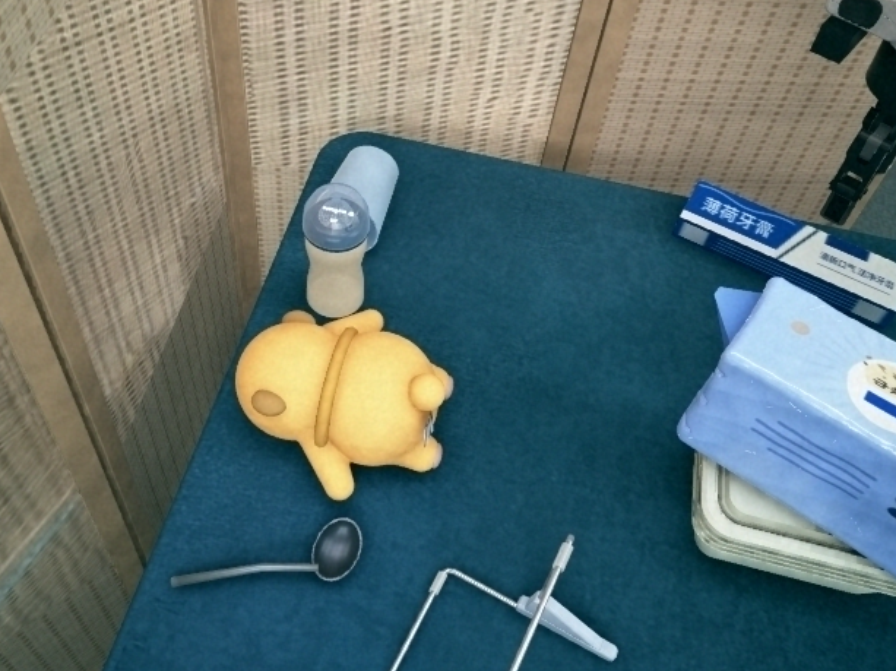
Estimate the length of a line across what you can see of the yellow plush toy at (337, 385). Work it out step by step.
True size ≈ 17.2 cm
Endpoints: (275, 326), (425, 470)
Size in the image = √((425 - 275)² + (470 - 326)²) = 208 px
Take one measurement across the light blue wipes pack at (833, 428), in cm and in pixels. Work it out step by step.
True size ≈ 14.6 cm
Endpoints: (785, 505), (891, 339)
Size in the image = √((891 - 785)² + (505 - 339)²) = 197 px
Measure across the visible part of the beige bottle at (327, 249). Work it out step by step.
True size ≈ 5.3 cm
Endpoints: (305, 249), (365, 249)
Size in the image = 365 - 305 = 60 px
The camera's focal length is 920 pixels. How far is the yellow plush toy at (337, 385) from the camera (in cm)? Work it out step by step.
Depth = focal length × true size / size in the image = 920 × 17.2 / 208 = 76.1 cm
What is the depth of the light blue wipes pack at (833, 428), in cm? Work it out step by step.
Depth = focal length × true size / size in the image = 920 × 14.6 / 197 = 68.2 cm
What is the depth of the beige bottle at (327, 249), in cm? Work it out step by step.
Depth = focal length × true size / size in the image = 920 × 5.3 / 60 = 81.3 cm
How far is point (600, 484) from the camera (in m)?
0.794
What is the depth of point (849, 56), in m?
1.113
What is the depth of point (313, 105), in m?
1.163
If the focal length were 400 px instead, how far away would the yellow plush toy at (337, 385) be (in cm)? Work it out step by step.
Depth = focal length × true size / size in the image = 400 × 17.2 / 208 = 33.1 cm
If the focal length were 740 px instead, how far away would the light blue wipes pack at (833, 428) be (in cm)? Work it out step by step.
Depth = focal length × true size / size in the image = 740 × 14.6 / 197 = 54.8 cm
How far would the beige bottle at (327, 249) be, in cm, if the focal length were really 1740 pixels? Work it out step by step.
Depth = focal length × true size / size in the image = 1740 × 5.3 / 60 = 153.7 cm
